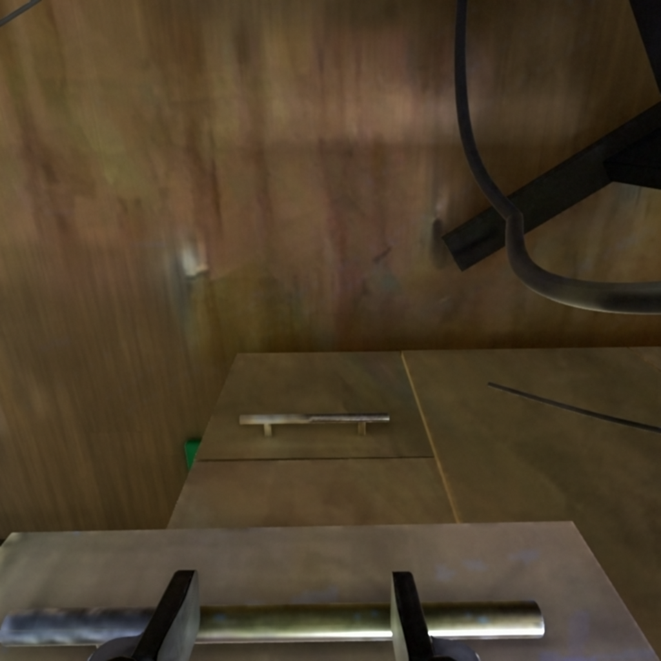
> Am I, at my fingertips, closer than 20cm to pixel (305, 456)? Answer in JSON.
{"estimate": false}
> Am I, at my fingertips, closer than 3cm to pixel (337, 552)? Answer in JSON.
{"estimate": false}
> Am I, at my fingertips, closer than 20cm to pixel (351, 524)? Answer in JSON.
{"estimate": false}
